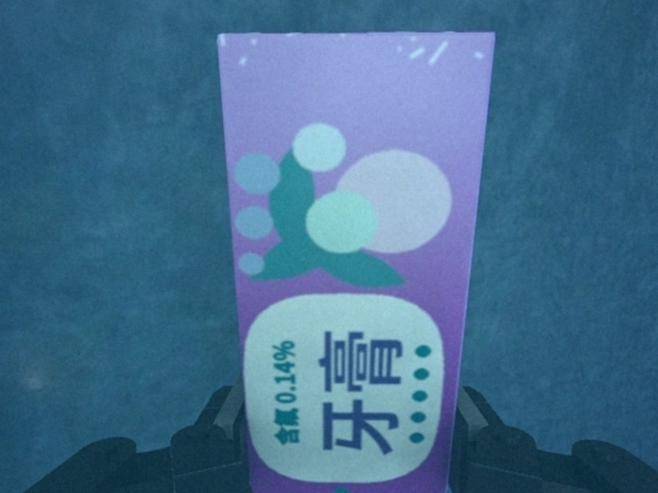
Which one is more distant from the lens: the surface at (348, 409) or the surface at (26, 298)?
The surface at (26, 298).
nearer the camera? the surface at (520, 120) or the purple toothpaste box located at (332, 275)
The purple toothpaste box located at (332, 275).
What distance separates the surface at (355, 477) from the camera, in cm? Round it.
12 centimetres.
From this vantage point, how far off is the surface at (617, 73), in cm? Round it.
42 centimetres.
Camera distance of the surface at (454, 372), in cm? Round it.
11 centimetres.
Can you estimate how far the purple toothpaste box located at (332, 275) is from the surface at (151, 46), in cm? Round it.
23 centimetres.
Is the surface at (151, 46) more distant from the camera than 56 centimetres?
No.
